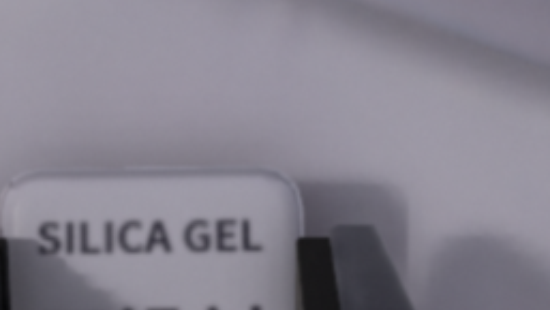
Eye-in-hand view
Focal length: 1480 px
In this image, which is closer: the spot at pixel 138,261 or the spot at pixel 309,16? Format: JSON
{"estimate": "spot at pixel 138,261"}
In this image, which is closer: the spot at pixel 354,306 or the spot at pixel 420,1? Format: JSON
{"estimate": "spot at pixel 354,306"}
Tell me the distance between the spot at pixel 97,45 and the spot at pixel 272,135. (Unit: centimetres) Format: JSON
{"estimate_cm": 2.2}
How far is it from the spot at pixel 138,261 over to the spot at pixel 420,1? (Unit: centimetres) Format: JSON
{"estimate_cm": 4.1}
Depth reading at the spot at pixel 272,135? (Unit: centimetres) Format: JSON
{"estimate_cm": 16.3}
What's the camera depth reading for the spot at pixel 97,45? (Unit: centimetres) Format: JSON
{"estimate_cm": 16.3}
How far from the camera would you say the spot at pixel 56,129 is? (Unit: centimetres) Format: JSON
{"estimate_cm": 16.2}
